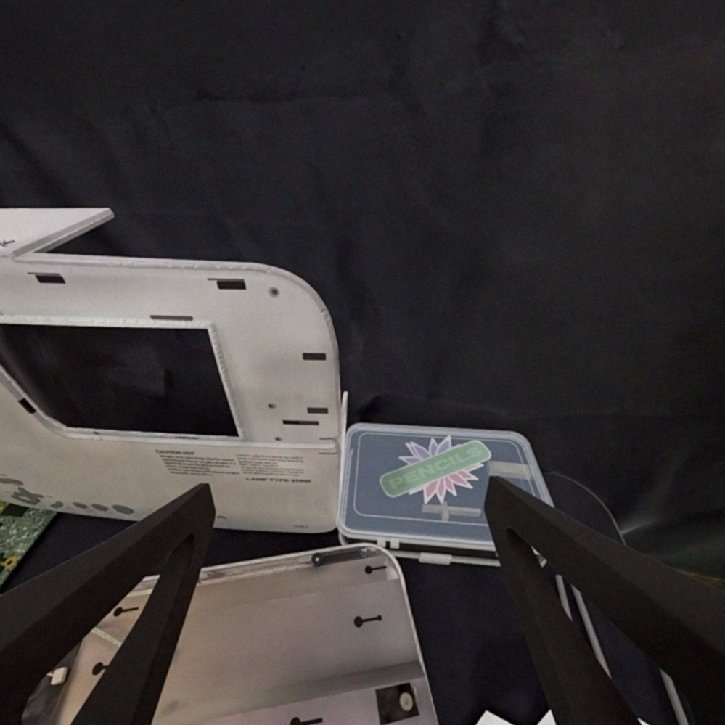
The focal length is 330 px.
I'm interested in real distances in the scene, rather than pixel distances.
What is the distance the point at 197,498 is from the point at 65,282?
115 mm

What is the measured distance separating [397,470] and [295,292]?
199 mm

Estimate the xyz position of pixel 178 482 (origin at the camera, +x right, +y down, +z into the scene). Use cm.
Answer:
(-13.5, 8.9, 22.8)

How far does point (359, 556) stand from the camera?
9.49 inches

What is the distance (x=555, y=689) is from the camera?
0.241 feet

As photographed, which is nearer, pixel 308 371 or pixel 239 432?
pixel 308 371

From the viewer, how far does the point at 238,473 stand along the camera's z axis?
0.217m

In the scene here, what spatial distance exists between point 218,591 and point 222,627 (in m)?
0.035

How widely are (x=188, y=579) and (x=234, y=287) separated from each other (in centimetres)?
10.3

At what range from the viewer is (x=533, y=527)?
8.0 cm

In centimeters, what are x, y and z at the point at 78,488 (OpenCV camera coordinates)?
(-22.6, 10.1, 24.4)

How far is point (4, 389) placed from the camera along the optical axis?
0.171m

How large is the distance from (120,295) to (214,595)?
0.209m

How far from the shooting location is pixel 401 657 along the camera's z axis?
18.4 cm

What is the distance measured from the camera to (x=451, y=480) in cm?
27.7

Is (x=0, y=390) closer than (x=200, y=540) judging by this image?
No

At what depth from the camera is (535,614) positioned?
8.1cm

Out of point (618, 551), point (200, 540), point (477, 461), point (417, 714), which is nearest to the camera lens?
point (618, 551)

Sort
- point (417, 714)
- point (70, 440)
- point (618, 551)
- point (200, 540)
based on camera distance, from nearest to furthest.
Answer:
point (618, 551) < point (200, 540) < point (417, 714) < point (70, 440)

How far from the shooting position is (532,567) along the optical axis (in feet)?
0.289

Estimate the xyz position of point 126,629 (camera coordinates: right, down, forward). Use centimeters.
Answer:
(-14.5, 16.4, 18.7)

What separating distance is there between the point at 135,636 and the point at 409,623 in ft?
0.564

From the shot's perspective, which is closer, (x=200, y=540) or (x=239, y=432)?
(x=200, y=540)
